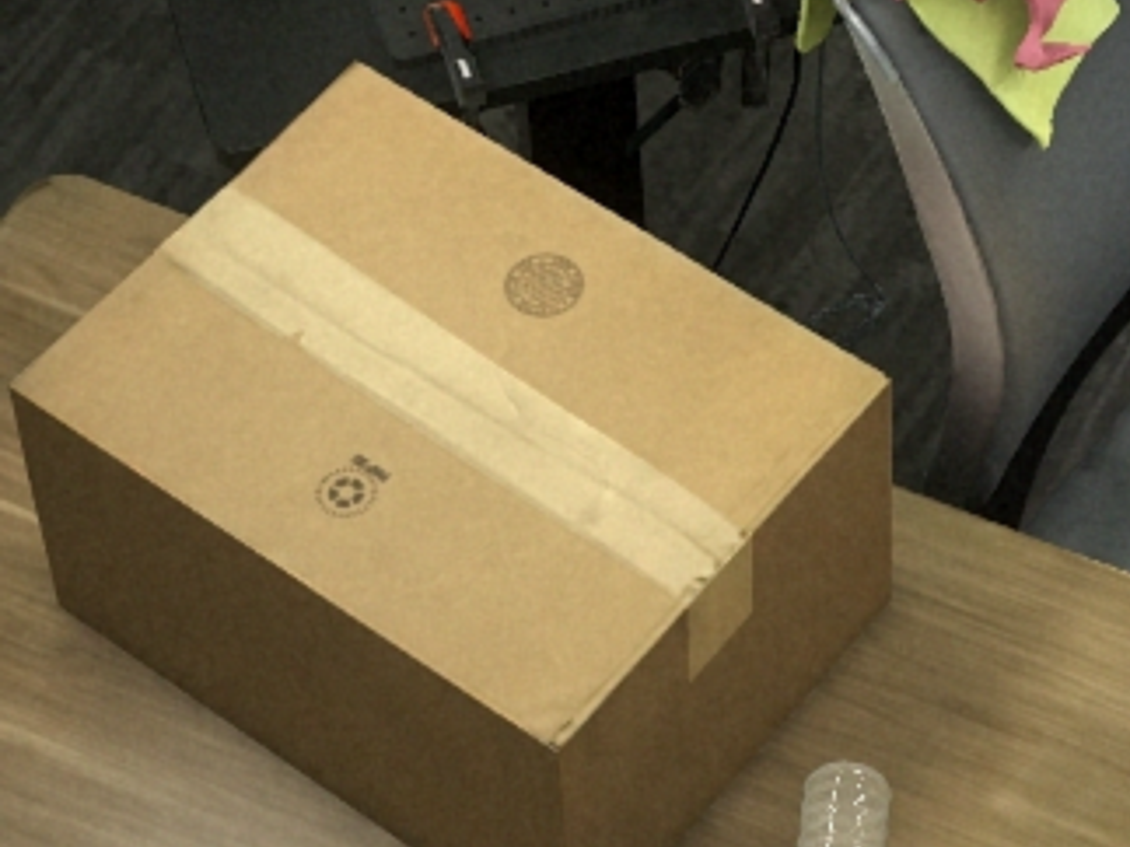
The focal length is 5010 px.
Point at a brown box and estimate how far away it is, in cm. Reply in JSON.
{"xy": [460, 502], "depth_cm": 321.5}
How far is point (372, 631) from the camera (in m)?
3.155
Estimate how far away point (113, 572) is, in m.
3.370
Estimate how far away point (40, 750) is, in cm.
340.6
